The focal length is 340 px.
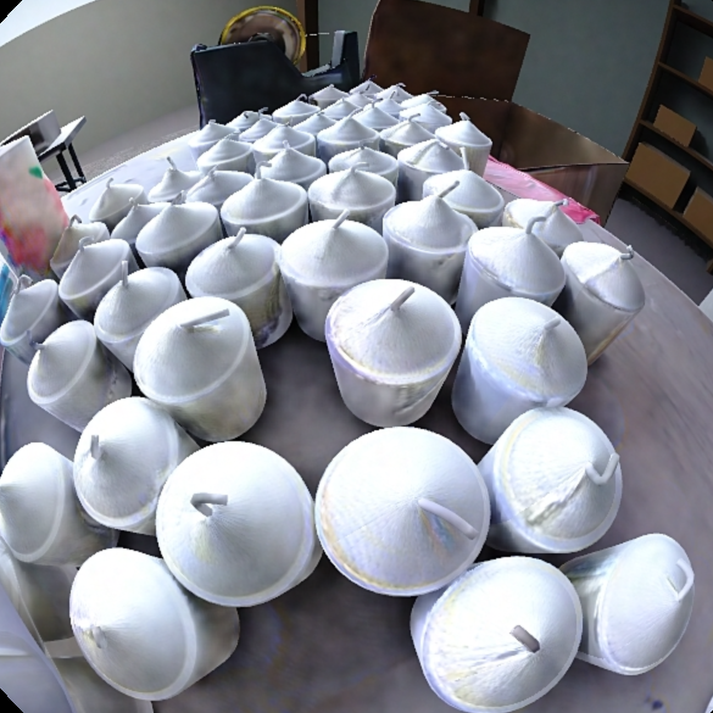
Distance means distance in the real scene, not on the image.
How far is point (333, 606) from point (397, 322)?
0.08 metres

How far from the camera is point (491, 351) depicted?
8.4 cm

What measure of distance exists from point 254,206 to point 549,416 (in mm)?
126

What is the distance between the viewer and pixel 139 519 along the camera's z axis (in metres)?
0.07

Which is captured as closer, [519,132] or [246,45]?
[246,45]

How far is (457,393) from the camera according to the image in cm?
10.7

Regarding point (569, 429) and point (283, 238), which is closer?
point (569, 429)

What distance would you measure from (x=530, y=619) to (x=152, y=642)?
75 mm

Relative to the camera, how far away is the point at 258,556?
5.8cm

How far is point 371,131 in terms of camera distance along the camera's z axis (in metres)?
0.18

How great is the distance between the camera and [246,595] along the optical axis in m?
0.06

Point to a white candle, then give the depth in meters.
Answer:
[221, 553], 0.056 meters

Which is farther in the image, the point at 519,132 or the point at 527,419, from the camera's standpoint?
the point at 519,132

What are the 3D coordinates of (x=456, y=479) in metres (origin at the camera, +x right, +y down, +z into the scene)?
(0.020, 0.025, 0.065)

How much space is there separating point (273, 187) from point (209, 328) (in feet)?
0.24

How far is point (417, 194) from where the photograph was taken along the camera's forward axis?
0.541 ft

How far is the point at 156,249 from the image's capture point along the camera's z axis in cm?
11.4

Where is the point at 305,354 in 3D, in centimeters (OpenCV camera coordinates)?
(-2.0, -0.1, 13.2)
